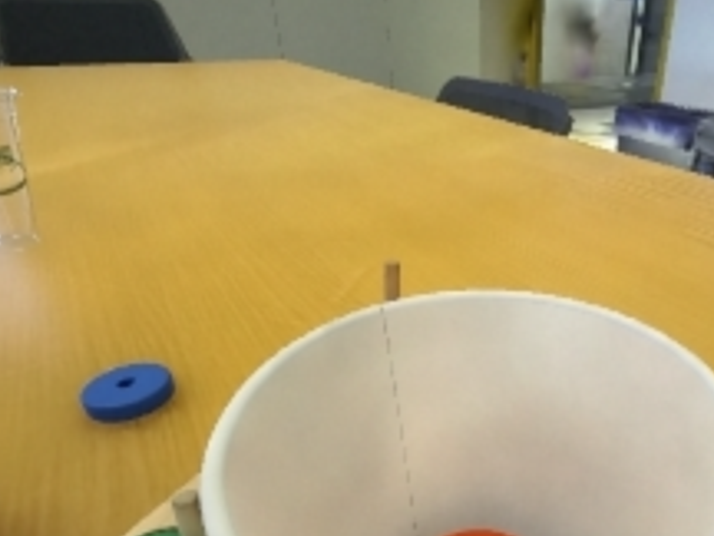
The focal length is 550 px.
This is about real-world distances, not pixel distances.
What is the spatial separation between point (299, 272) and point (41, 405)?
0.172 metres

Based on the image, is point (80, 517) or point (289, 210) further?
point (289, 210)

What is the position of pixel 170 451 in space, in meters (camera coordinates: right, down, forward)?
(-0.072, 0.083, 0.262)

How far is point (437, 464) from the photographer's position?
0.142 meters

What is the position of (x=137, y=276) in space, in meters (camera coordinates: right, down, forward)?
(-0.138, 0.014, 0.451)

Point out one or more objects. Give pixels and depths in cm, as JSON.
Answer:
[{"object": "blue disc", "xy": [140, 395], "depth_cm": 28.7}]

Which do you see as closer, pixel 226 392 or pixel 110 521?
pixel 110 521

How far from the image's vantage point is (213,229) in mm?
533

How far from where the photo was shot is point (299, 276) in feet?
1.390

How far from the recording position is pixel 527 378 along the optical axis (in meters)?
0.130

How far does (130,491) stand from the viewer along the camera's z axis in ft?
0.797

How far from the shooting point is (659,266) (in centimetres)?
37.5

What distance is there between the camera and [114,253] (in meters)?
0.499

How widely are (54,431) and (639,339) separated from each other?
26.9 centimetres

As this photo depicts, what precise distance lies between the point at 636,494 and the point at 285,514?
7.5 cm

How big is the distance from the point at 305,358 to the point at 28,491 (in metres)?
0.191

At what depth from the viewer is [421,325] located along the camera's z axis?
5.13 inches
